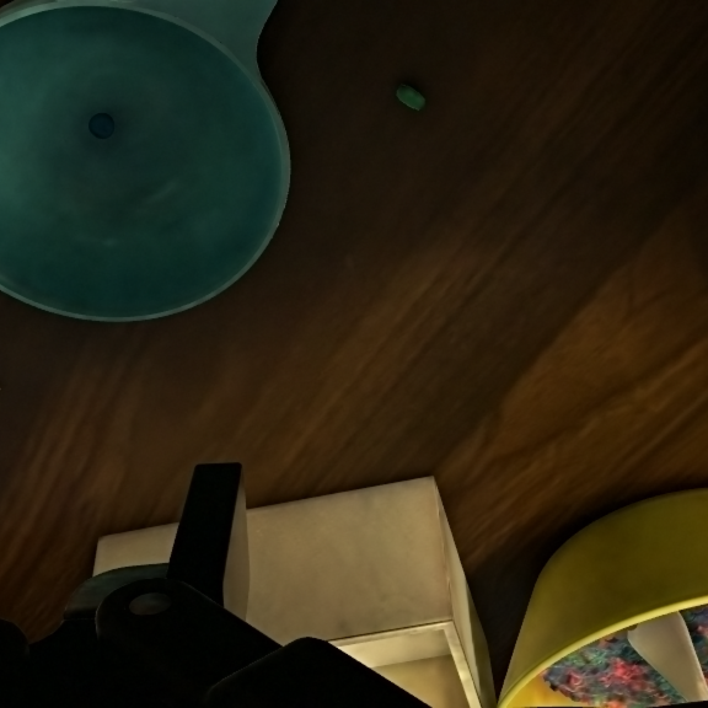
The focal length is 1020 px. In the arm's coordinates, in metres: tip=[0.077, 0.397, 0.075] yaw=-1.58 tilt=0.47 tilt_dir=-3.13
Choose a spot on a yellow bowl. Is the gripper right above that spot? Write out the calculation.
Yellow bowl: pixel (677, 564)
Spot straight below the gripper: (426, 83)
Gap right in the image ≈ 0.087 m
Gap up in the image ≈ -0.154 m
Image right, in the arm's axes = (cos(yaw), sin(yaw)) = (cos(-1.58), sin(-1.58)) = (-0.009, -1.000)
Image up, in the arm's axes = (-sin(yaw), cos(yaw)) = (1.000, -0.009)
Move = gap right * image right + gap up * image up = 0.087 * (-0.009, -1.000) + (-0.154) * (1.000, -0.009) = (-0.155, -0.086) m
Target = tip + move = (0.077, 0.397) + (-0.155, -0.086) = (-0.078, 0.311) m
Length of the move = sqrt((-0.155)^2 + (-0.086)^2) = 0.177 m
Lined up (within 0.02 m)? 0.177 >= 0.02, so no
